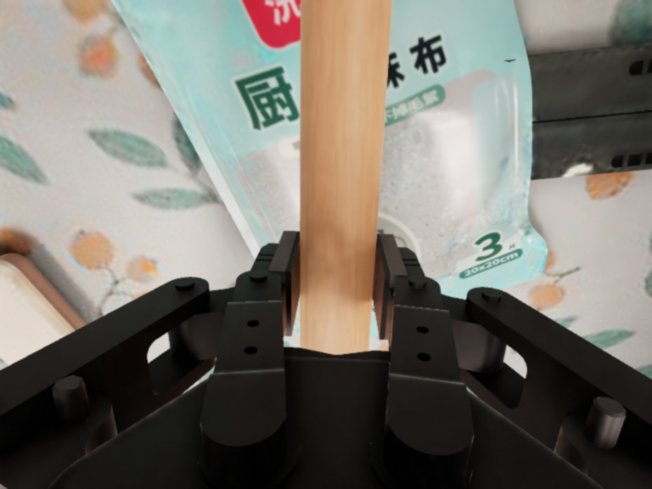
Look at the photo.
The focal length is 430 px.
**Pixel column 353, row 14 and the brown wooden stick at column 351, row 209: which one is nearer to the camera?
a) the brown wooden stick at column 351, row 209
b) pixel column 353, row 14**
b

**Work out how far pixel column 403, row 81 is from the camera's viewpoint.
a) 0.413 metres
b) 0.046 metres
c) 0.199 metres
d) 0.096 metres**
c

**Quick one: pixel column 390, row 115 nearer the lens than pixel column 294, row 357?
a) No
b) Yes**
a

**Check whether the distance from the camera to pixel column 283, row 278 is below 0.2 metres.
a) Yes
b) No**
a

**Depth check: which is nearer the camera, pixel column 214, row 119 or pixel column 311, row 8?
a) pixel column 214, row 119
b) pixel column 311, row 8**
b

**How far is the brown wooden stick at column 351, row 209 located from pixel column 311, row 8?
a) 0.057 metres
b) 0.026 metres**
a

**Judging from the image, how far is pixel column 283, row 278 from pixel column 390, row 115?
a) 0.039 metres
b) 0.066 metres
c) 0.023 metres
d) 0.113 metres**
d

